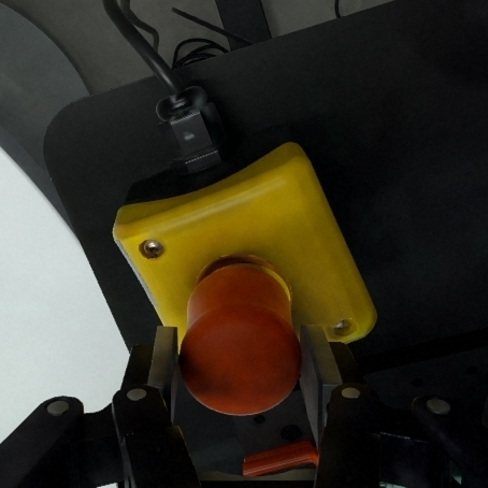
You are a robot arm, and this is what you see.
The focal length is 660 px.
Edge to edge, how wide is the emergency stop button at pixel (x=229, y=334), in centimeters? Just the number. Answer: 3.5
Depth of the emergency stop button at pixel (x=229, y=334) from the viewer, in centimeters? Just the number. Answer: 19.2
